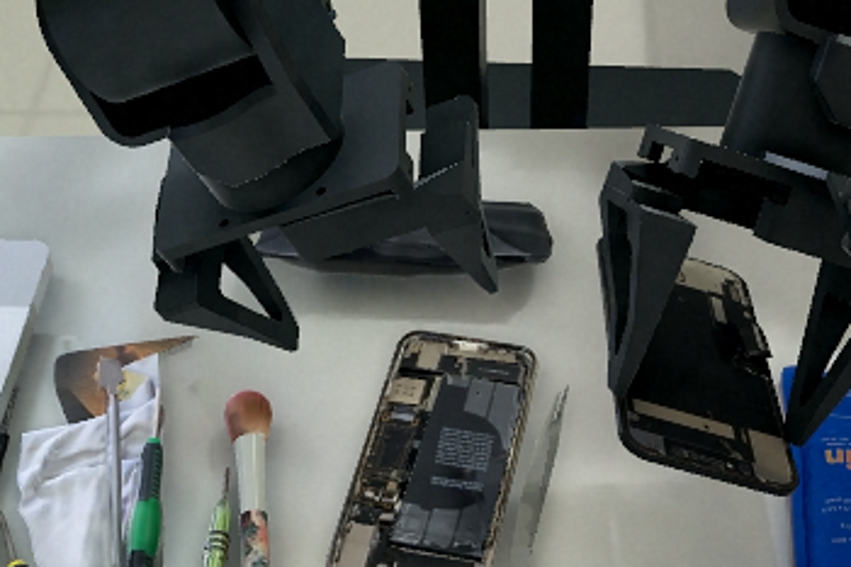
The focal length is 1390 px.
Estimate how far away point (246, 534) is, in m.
0.635
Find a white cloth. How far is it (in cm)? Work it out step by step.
Location: (57, 470)
Edges: (22, 499), (109, 495)
Size in the image = √((109 − 22)² + (499 − 495)²) = 87 px
Actual size ≈ 4.1 cm
Depth = focal length × actual size ÷ size in the image = 1390 × 4.1 ÷ 87 = 65.5 cm
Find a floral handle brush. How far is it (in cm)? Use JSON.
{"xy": [246, 431], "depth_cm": 66.8}
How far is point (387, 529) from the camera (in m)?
0.648
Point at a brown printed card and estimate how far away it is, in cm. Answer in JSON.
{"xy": [71, 368], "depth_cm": 71.9}
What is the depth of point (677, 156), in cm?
49.5
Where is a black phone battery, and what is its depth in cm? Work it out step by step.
Location: (460, 504)
Edges: (416, 455), (503, 478)
Size in the image = √((503 − 416)² + (478 − 455)²) = 90 px
Actual size ≈ 4.4 cm
Depth = focal length × actual size ÷ size in the image = 1390 × 4.4 ÷ 90 = 68.0 cm
